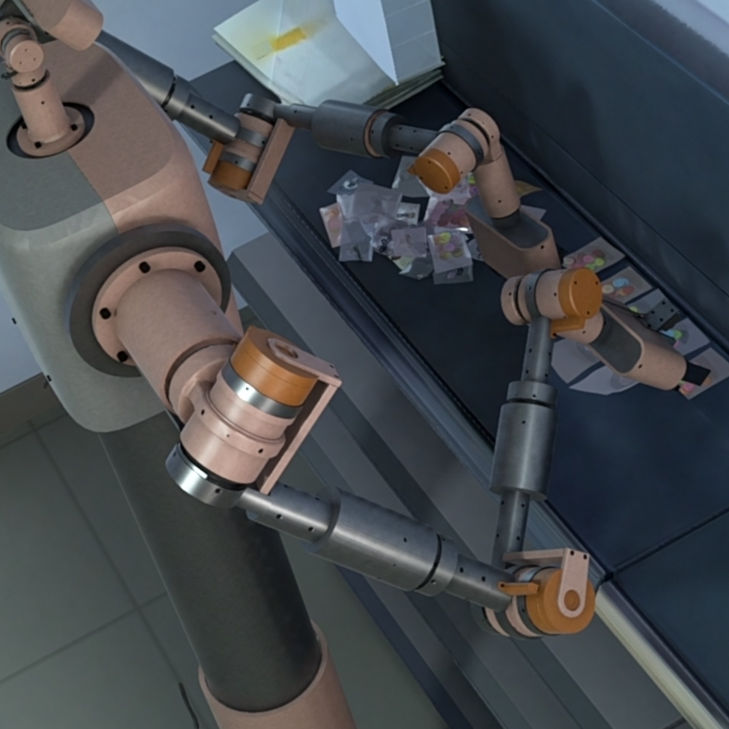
Relative to the camera, the plastic packet near x=382, y=203 sits at a depth of 250 cm.
Relative to the camera, the spot at x=526, y=643 sits at a depth of 241 cm.
The camera's distance to the spot at x=8, y=323 comes out to 389 cm.
